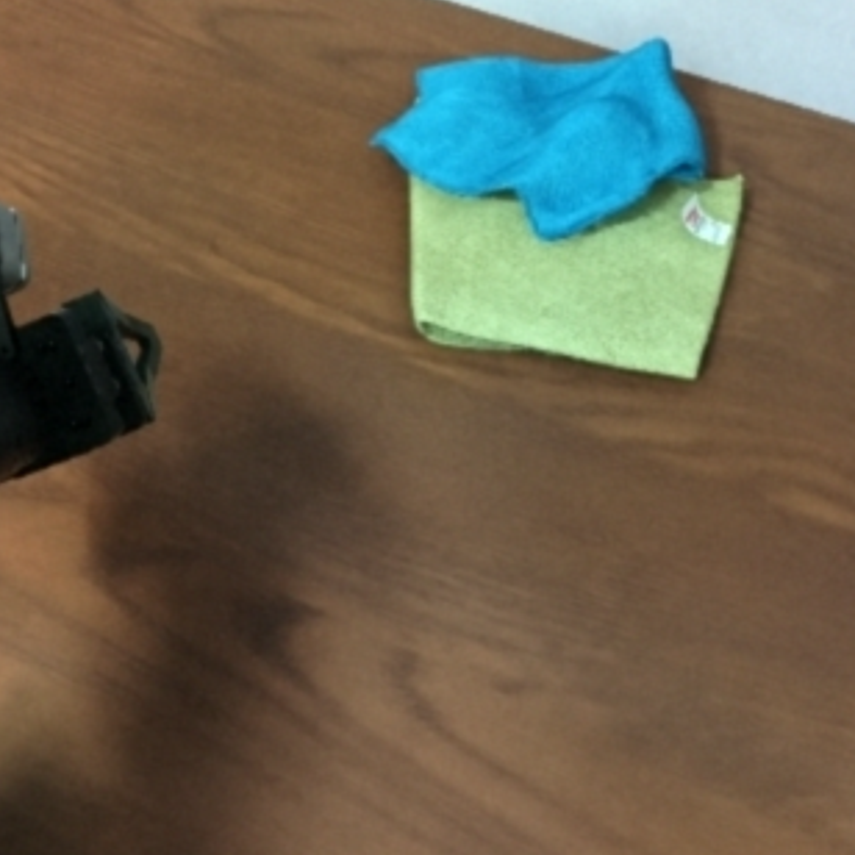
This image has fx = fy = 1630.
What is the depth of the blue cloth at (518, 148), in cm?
109.0
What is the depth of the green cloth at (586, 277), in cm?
103.3
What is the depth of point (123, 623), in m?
0.850
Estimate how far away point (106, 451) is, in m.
0.933
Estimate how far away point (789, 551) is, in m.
0.883
